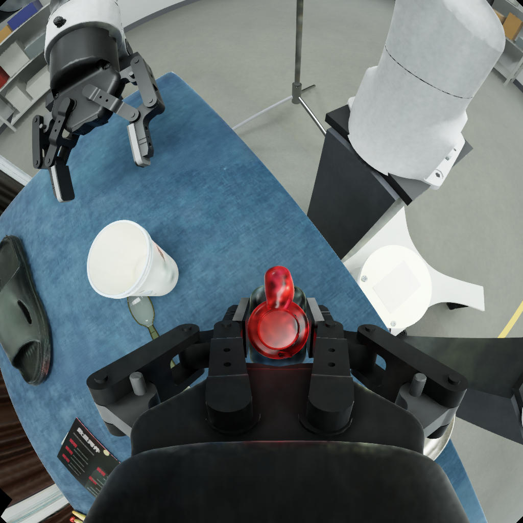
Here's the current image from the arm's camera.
fingertips to the paper cup located at (127, 261) along approach axis:
9.6 centimeters.
lateral correction for the paper cup located at (127, 261):
Left.
the white paper cup located at (157, 273) depth estimate:
21.8 centimeters.
left/right shift for the white paper cup located at (157, 273):
Left 11.0 centimeters.
